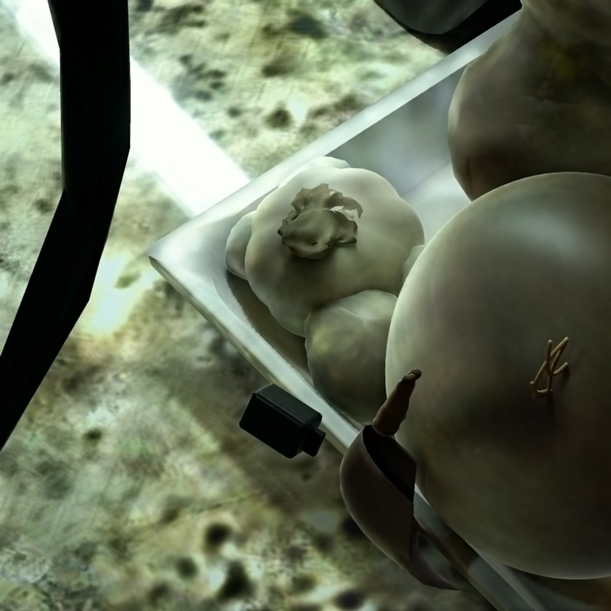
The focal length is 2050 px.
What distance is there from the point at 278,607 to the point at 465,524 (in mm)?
71

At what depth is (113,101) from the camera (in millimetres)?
255

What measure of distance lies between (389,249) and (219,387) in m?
0.06

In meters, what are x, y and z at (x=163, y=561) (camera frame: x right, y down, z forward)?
(-0.035, 0.063, 0.507)

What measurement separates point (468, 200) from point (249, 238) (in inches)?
2.73

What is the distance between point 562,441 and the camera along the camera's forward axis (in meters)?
0.42

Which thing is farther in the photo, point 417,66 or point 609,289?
point 417,66

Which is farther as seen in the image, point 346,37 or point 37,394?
point 346,37

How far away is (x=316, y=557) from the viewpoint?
50.3cm

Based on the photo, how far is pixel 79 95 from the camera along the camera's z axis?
25.3 cm

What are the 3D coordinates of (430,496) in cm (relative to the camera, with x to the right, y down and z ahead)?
(2.7, 4.2, 44.9)

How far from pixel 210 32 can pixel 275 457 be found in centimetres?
16.1

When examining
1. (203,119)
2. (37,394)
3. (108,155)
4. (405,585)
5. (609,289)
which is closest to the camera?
(108,155)

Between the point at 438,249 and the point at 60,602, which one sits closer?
the point at 438,249

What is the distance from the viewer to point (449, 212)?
21.91 inches

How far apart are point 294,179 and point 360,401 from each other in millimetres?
62

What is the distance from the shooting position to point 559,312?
42.2 cm

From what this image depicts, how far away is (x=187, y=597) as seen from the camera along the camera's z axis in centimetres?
50.0

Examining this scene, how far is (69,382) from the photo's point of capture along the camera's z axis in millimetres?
546

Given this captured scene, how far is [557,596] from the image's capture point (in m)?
0.48

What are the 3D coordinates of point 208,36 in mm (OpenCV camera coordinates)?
(-30, -82, 625)

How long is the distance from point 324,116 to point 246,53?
0.04 meters

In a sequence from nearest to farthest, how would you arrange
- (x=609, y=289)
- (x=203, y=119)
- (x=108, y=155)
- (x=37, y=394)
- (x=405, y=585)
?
(x=108, y=155) → (x=609, y=289) → (x=405, y=585) → (x=37, y=394) → (x=203, y=119)
